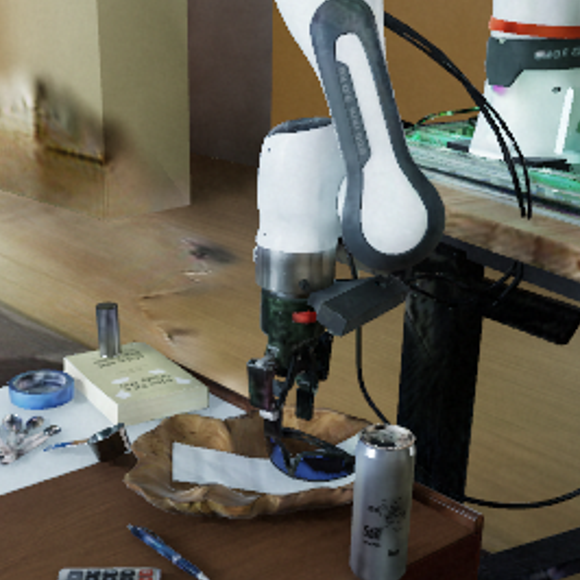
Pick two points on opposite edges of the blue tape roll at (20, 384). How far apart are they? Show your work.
Actual size ≈ 9.1 cm
Opposite edges: (9, 390), (74, 390)
Size in the image = 74 - 9 = 65 px
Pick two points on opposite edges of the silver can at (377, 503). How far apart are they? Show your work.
Actual size ≈ 5.6 cm
Opposite edges: (353, 502), (411, 506)
Size in the image = √((411 - 353)² + (506 - 502)²) = 58 px
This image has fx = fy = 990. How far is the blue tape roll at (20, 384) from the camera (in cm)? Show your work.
Distance = focal length · actual size / size in the image = 990 · 9.1 / 65 = 138.6 cm
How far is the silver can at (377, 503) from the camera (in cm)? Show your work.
Distance = focal length · actual size / size in the image = 990 · 5.6 / 58 = 95.6 cm
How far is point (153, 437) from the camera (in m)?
1.20
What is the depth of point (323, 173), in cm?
102.2
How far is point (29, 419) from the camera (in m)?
1.35
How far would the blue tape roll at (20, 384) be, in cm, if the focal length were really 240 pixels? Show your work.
Distance = focal length · actual size / size in the image = 240 · 9.1 / 65 = 33.6 cm
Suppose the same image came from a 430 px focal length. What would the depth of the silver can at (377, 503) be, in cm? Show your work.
Distance = focal length · actual size / size in the image = 430 · 5.6 / 58 = 41.5 cm
